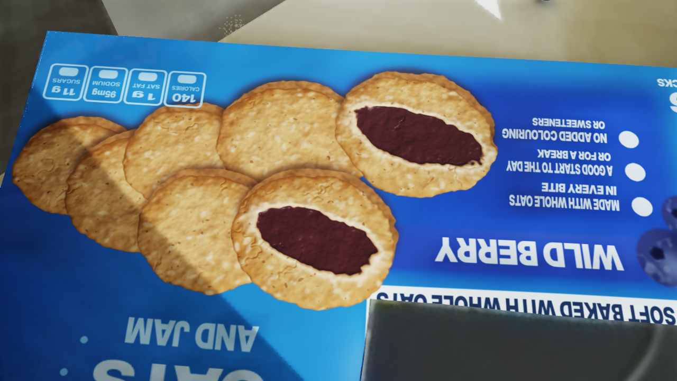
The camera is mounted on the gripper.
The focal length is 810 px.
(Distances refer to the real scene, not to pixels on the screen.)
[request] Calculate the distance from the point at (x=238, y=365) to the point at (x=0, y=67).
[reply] 0.397m or so.
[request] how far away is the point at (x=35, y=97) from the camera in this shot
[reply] Estimated at 0.224m.
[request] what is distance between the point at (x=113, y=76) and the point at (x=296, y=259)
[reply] Best guess: 0.078m.
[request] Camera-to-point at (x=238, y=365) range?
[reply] Its depth is about 0.187m.
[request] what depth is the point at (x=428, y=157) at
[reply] Roughly 0.219m from the viewpoint.
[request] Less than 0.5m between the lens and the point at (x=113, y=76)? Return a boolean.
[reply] true
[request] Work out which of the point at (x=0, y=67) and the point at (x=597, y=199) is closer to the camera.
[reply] Pretty sure it's the point at (x=597, y=199).
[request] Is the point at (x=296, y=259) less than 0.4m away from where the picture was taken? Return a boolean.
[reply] true
